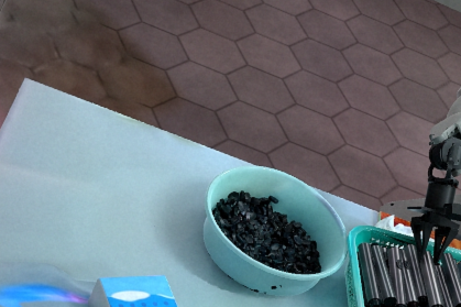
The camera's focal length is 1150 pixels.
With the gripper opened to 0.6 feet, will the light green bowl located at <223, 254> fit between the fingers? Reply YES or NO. NO
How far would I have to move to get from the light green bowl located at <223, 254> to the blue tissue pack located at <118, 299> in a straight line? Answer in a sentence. It comes to 1.0 feet.
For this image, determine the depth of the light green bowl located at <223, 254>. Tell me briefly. Roughly 7.3 feet.
